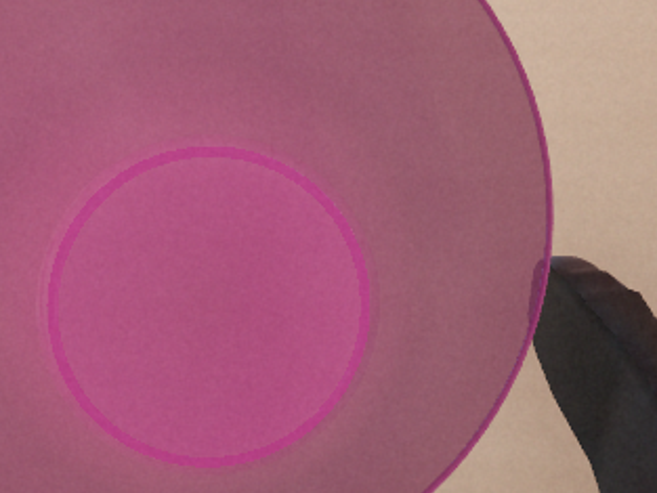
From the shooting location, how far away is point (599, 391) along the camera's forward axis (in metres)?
0.125

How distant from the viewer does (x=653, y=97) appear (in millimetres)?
210

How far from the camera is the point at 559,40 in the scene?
0.211 metres

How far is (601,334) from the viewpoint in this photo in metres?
0.123

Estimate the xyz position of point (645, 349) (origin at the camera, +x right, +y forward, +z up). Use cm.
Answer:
(3.0, 11.7, -1.0)

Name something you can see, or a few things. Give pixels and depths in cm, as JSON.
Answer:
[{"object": "purple plastic cup", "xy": [315, 259], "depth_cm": 20.2}]

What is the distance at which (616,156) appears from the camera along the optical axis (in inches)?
8.20

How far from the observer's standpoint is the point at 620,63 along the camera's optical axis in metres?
0.211

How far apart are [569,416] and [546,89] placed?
8.9 cm

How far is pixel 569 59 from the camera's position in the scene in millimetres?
211

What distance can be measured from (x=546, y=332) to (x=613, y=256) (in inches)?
2.79

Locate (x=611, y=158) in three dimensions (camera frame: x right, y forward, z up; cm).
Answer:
(4.8, 20.8, 1.5)

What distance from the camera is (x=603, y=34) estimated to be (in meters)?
0.212

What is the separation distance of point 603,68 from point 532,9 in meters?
0.016
